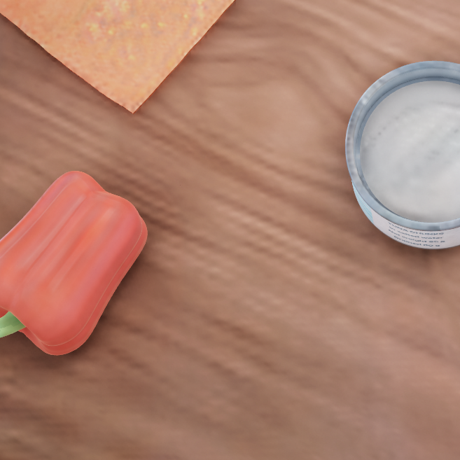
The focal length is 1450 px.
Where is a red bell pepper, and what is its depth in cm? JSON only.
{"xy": [89, 257], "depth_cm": 53.2}
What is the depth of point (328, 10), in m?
0.58
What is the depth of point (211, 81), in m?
0.58
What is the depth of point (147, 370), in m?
0.56
